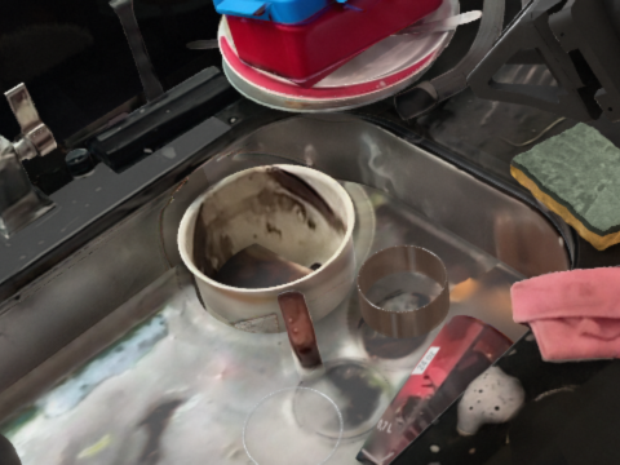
depth at the brown glass at 432,261: 82.1 cm
the long black bar at 125,144 farther than the pink cloth at 566,327 by: 19.4 cm
range to the cream saucepan at 322,208: 89.0 cm
